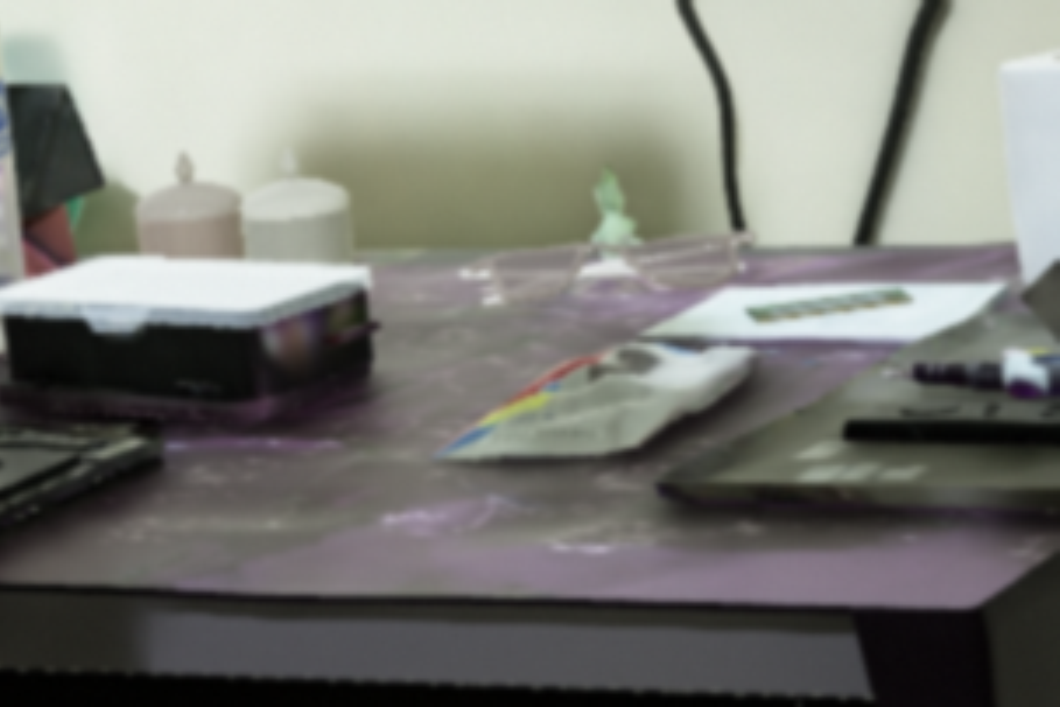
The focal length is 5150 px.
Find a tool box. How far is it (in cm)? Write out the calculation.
Pixel: (61, 355)
Edge pixels: (3, 330), (374, 347)
Size in the image = sqrt((374 - 3)**2 + (347 - 330)**2) = 371 px
True size ~ 16.8 cm
Distance from the camera = focal length * true size / size in the image = 5150 * 16.8 / 371 = 233.2 cm
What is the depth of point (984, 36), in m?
2.414
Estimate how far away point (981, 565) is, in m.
1.852
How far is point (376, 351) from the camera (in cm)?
234.6
